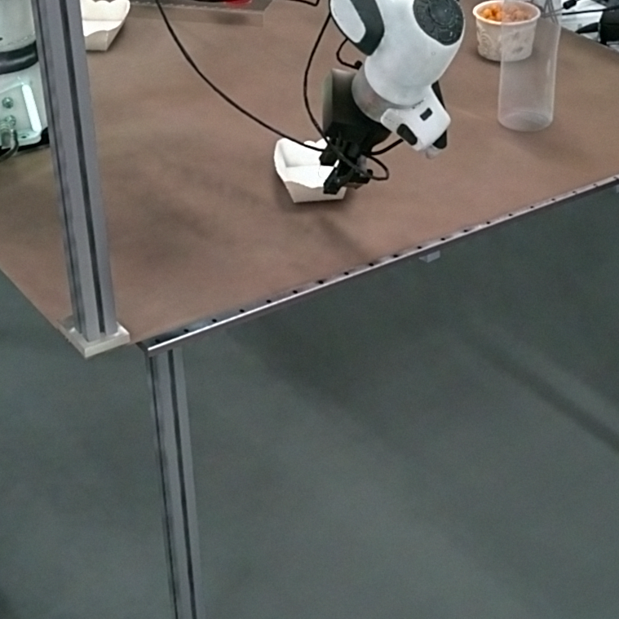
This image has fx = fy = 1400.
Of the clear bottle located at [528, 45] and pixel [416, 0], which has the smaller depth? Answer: Pixel [416, 0]
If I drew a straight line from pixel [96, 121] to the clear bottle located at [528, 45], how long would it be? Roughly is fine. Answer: 0.7 m
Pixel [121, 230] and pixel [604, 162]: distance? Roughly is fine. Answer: 0.7 m
